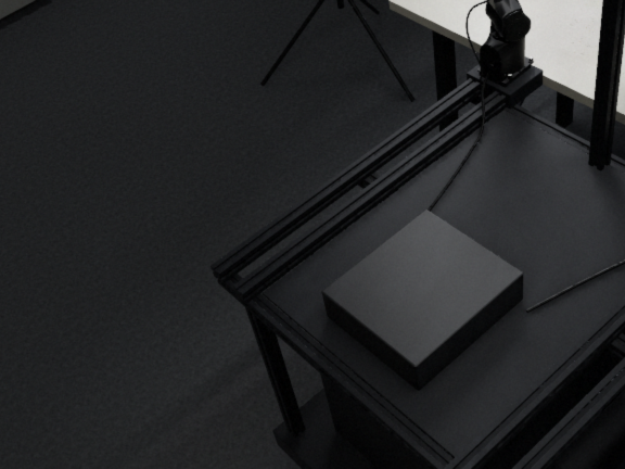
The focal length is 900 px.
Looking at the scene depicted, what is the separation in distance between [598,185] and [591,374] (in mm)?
369

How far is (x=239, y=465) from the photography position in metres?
2.255

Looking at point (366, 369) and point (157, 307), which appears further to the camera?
point (157, 307)

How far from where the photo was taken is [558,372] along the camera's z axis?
4.666ft

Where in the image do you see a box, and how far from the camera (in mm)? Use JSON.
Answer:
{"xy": [392, 315], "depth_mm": 1488}

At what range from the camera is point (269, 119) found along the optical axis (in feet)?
10.366

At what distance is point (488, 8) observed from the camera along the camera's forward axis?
1.843 metres

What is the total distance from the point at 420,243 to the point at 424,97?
1.616m

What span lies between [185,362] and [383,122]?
1.096 metres

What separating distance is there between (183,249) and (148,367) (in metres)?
0.438

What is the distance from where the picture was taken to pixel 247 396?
2389 millimetres

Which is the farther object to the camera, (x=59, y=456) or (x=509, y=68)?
(x=59, y=456)

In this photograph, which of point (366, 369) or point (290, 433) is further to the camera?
point (290, 433)

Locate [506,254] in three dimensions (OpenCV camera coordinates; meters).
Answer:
(0.351, 0.036, 1.628)

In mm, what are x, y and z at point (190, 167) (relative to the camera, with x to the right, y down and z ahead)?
(-412, -226, 3053)

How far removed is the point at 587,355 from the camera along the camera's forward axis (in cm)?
142.9

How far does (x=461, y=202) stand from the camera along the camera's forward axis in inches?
68.23

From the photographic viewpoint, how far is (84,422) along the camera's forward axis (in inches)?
95.15
